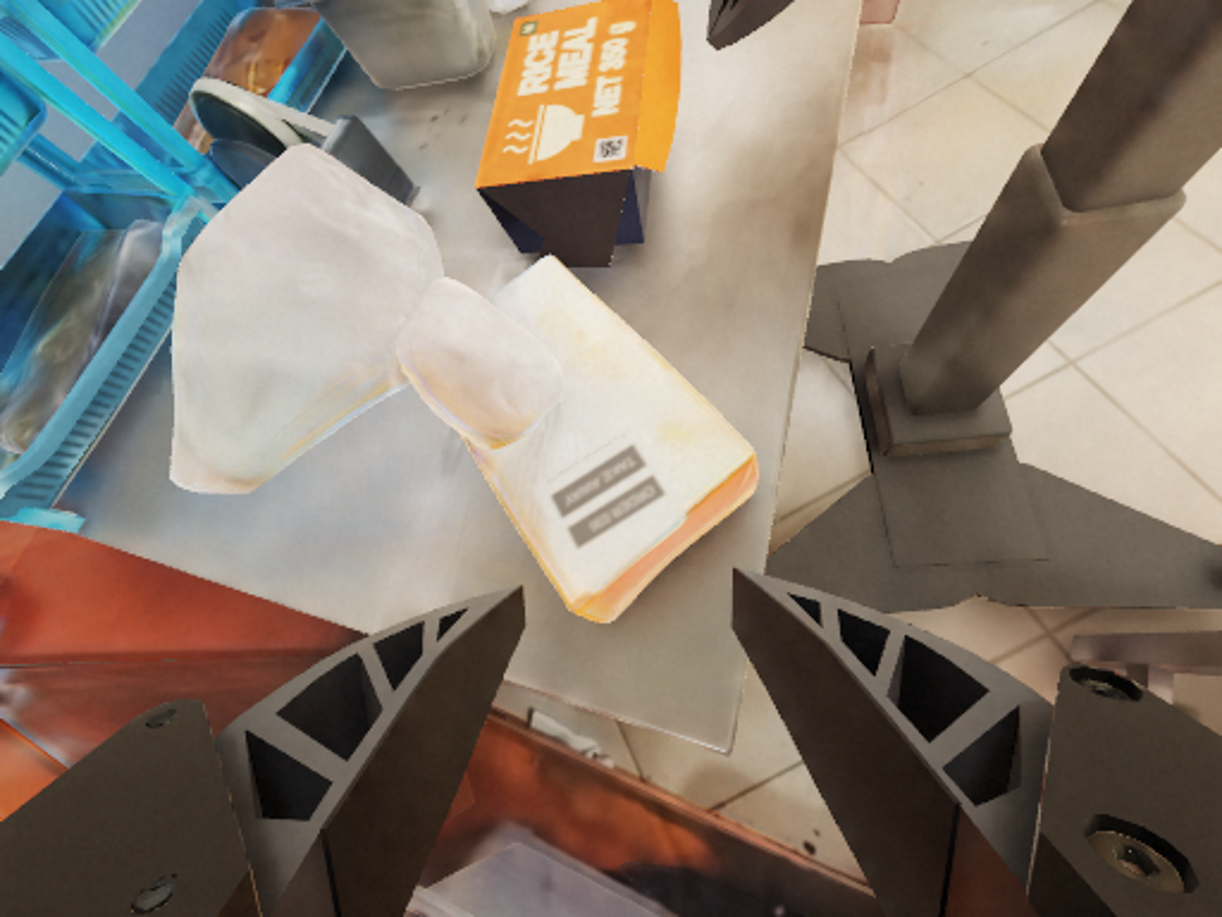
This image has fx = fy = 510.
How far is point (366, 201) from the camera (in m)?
0.208
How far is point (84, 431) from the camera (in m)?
0.398
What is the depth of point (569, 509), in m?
0.251
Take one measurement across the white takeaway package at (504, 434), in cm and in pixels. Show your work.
Actual span ≈ 25.7 cm
Edges: (176, 284), (710, 529)
Apparent span = √((710 − 176)² + (529 − 284)²) = 588 px
